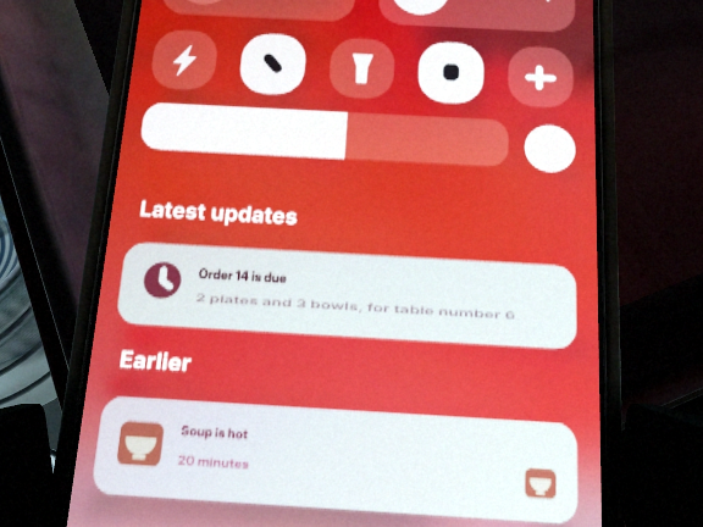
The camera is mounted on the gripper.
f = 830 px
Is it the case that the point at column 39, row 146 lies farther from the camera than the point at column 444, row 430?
yes
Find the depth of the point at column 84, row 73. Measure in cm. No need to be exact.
around 23 cm
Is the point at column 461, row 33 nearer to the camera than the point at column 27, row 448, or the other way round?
the point at column 27, row 448
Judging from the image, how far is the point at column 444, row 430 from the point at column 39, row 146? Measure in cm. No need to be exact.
around 13 cm
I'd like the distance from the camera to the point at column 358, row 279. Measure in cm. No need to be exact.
around 12 cm
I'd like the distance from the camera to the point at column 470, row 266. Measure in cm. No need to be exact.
around 12 cm
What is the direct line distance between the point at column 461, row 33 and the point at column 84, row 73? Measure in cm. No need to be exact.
around 14 cm
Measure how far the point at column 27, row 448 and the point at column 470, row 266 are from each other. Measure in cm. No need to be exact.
around 6 cm
